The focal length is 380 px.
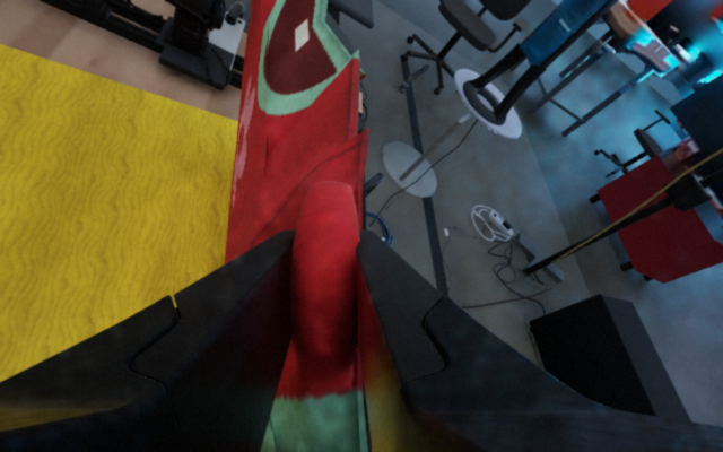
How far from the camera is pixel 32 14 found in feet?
1.903

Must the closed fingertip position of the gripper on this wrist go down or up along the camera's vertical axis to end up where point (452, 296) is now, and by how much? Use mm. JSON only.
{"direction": "down", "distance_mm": 348}

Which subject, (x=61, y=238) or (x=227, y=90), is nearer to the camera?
(x=61, y=238)

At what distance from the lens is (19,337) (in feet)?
1.057

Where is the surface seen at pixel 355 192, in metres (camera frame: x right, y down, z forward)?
(-0.001, -0.008, 0.091)

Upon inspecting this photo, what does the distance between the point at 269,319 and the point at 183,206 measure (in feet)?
1.477

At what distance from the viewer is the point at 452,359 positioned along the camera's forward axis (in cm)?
3.8

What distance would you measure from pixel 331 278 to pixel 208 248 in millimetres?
426

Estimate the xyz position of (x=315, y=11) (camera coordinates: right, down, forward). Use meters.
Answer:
(-0.028, -0.133, 0.235)

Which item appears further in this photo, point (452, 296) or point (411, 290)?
point (452, 296)

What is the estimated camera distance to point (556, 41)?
164.1 centimetres

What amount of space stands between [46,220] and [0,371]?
143 mm

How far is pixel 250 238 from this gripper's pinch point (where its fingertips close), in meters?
0.059

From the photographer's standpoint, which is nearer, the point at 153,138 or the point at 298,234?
the point at 298,234

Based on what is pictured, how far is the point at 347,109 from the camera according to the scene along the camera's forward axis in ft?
0.471

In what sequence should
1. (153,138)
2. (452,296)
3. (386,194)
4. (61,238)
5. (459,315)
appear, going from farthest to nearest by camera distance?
(386,194)
(452,296)
(153,138)
(61,238)
(459,315)

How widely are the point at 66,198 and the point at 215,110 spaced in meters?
0.337

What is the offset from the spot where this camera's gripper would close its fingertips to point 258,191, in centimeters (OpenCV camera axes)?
(-4.2, -2.3, 9.3)

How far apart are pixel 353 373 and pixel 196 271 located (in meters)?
0.398

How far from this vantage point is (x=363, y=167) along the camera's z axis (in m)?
0.098

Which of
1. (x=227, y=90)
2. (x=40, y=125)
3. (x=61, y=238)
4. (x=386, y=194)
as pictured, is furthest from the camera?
(x=386, y=194)

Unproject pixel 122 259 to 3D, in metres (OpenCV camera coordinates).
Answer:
(-0.250, 0.035, 0.396)

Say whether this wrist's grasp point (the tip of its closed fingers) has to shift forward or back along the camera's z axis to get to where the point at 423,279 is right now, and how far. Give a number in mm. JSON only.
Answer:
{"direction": "back", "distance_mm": 30}

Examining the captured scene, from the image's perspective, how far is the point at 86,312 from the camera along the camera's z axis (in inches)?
14.02

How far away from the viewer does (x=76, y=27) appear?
61.0cm

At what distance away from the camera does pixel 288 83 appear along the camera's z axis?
219mm

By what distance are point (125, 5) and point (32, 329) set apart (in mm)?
604
